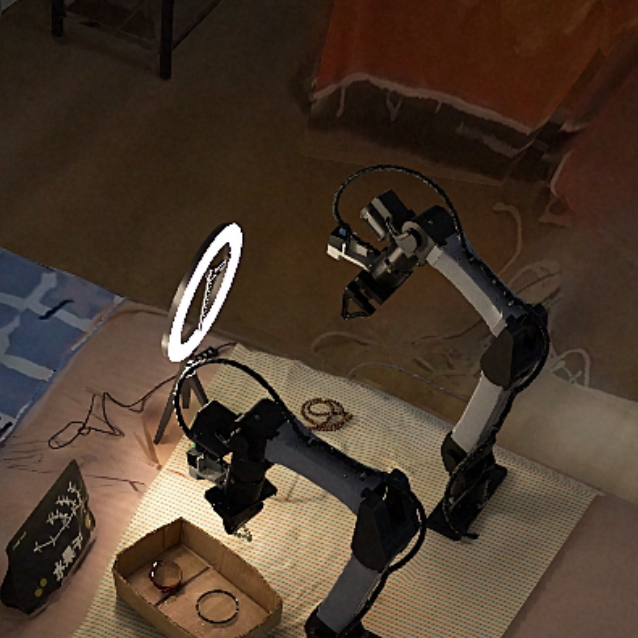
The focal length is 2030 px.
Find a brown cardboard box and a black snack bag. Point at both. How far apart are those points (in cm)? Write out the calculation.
Brown cardboard box: pixel (233, 575), depth ≈ 337.2 cm
Black snack bag: pixel (68, 509), depth ≈ 334.4 cm
Difference across the image ≈ 29.0 cm
Depth difference = 337.2 - 334.4 = 2.8 cm
Distance = sqrt(difference across the image^2 + depth difference^2) = sqrt(29.0^2 + 2.8^2) = 29.1 cm
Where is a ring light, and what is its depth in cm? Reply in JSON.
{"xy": [207, 315], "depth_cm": 351.7}
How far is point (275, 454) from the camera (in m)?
3.013
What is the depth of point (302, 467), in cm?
300.4
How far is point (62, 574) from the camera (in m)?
3.313
